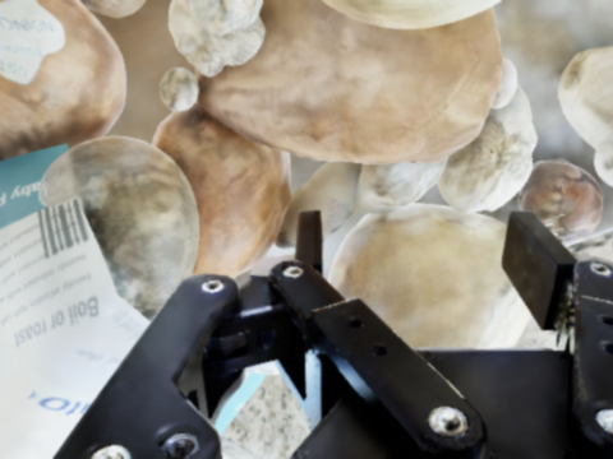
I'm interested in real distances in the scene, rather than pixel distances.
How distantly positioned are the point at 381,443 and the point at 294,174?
204mm

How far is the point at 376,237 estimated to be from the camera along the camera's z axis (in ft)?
0.702

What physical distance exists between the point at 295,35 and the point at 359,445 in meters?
0.138

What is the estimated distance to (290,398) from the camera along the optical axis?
1.129 ft

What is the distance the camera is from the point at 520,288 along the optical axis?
0.153 metres

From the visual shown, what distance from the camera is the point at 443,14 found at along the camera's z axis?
0.407 ft

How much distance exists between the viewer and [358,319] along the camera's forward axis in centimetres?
9.7

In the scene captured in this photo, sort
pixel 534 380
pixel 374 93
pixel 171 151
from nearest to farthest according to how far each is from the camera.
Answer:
pixel 534 380
pixel 374 93
pixel 171 151

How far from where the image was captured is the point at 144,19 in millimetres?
226

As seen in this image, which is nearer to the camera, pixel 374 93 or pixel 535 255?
pixel 535 255

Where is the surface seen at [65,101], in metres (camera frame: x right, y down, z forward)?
(-0.083, -0.044, 0.181)

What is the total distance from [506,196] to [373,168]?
5.6 cm

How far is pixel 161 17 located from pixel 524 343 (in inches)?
11.97

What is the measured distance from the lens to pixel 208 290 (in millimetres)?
116

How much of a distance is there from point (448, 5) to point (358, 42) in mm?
48

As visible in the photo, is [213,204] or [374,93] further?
[213,204]

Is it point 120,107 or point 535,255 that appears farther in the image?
point 120,107

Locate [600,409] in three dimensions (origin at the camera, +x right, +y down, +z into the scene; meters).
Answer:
(0.045, 0.028, 0.076)

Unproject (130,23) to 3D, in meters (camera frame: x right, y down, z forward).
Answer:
(-0.077, -0.091, 0.229)

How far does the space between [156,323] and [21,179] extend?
0.107 metres

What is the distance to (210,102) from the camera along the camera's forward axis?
19.3 centimetres

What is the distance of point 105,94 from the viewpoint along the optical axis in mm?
192

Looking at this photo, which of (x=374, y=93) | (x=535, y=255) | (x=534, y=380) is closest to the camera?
(x=534, y=380)
